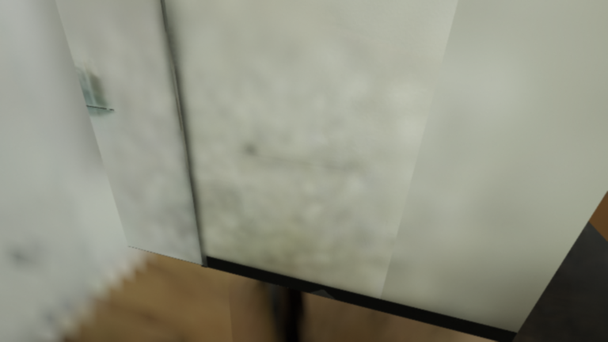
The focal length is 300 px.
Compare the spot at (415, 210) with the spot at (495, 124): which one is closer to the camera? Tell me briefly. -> Going with the spot at (495, 124).
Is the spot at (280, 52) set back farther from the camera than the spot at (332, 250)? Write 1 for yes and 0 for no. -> 0
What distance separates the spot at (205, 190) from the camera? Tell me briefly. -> Maybe 6.8 feet.
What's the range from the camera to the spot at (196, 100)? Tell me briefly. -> It's roughly 5.8 feet from the lens.
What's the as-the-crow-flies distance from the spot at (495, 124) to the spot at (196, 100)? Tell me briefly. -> 5.2 feet or so.
